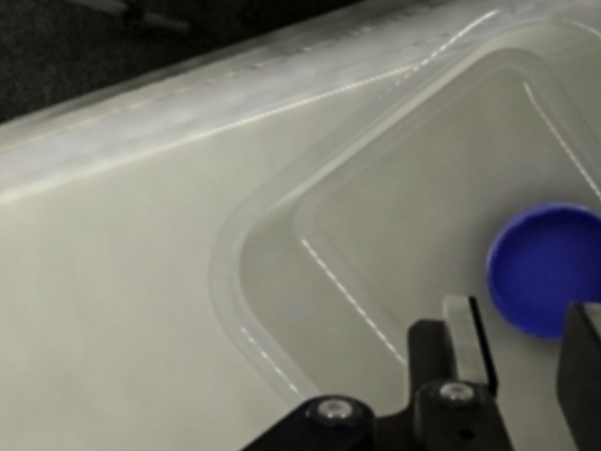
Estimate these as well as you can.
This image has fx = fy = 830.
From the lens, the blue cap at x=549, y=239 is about 24.0 centimeters away.
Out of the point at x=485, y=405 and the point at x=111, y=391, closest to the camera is the point at x=485, y=405.
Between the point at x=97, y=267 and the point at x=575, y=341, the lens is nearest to the point at x=575, y=341.
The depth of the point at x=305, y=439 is 11.0 centimeters.
